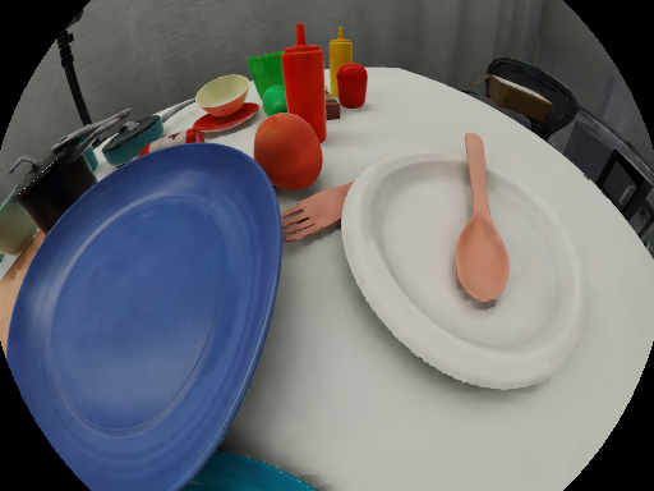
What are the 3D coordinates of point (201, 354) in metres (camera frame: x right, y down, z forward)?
(-0.058, 0.050, 0.089)

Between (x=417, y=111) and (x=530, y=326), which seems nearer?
(x=530, y=326)

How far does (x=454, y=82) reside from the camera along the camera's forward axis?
969mm

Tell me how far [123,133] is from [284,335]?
430 millimetres

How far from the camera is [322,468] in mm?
62

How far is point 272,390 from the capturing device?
0.084 metres

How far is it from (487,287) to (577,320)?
64 millimetres

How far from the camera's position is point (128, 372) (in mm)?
78

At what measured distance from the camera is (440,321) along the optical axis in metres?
0.098

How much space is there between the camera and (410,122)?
0.249 m

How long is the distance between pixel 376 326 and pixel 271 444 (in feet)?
0.231

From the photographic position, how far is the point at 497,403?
7.0 cm

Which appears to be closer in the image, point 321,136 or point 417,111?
point 321,136

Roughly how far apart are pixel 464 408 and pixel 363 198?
4.66 inches

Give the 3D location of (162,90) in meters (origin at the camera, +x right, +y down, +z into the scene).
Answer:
(-0.546, -0.516, 0.523)

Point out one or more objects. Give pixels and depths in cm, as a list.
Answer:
- red squeeze bottle (311, 95): 16.8 cm
- black cookware (86, 133): 13.5 cm
- pink utensil (471, 246): 11.9 cm
- reddish fruit (284, 138): 13.0 cm
- blue plate (106, 289): 10.9 cm

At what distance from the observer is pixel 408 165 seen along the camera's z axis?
0.154 meters

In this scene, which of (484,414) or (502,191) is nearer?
(484,414)
